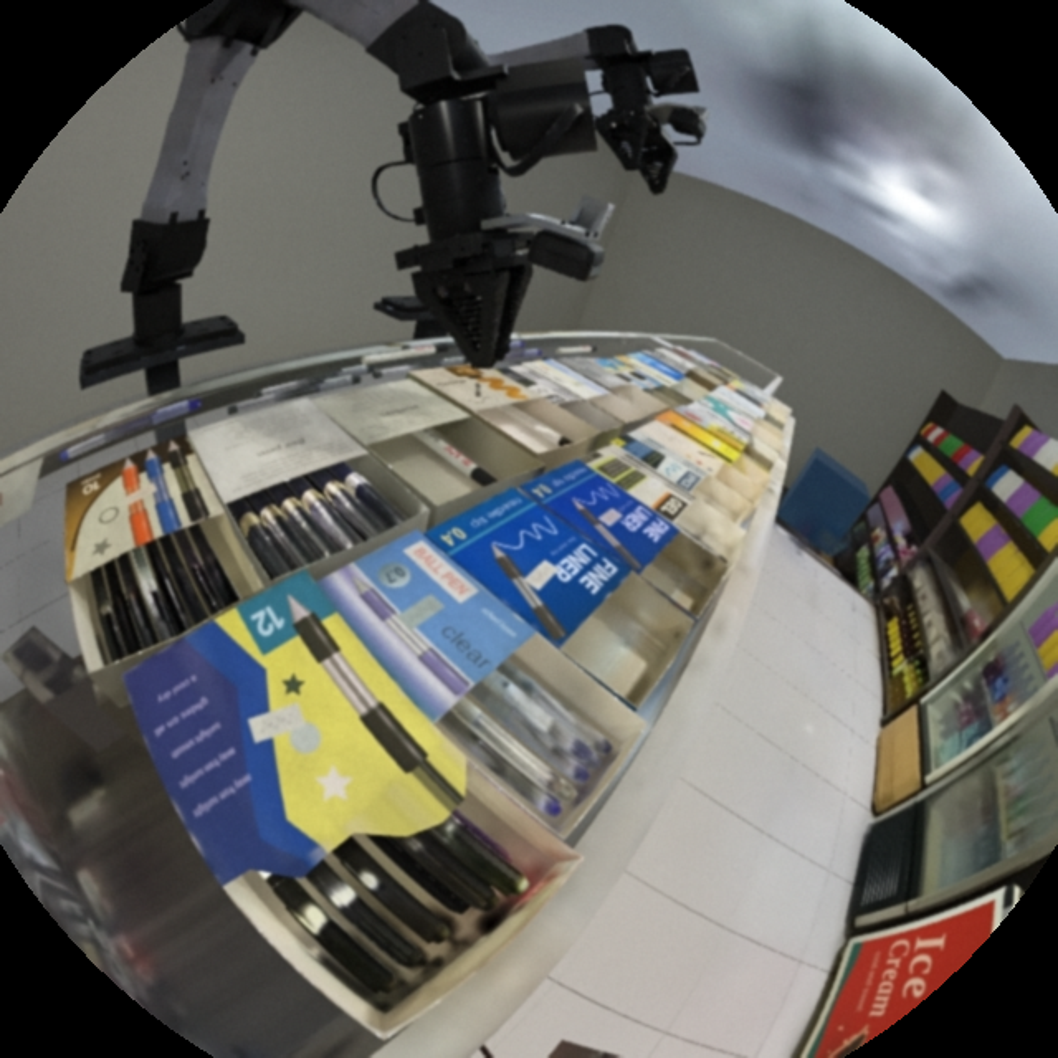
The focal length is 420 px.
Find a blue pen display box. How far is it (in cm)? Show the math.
Location: (640, 633)
Edge pixels: (471, 508), (667, 669)
Apparent size = √((667 - 471)² + (669 - 508)²) = 254 px
Actual size ≈ 14.8 cm
Distance = focal length · actual size / apparent size = 420 · 14.8 / 254 = 24.5 cm
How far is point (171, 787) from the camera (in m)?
0.086
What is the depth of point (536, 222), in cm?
20.7
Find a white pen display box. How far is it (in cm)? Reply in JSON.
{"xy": [465, 394], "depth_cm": 34.6}
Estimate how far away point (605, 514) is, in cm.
28.0
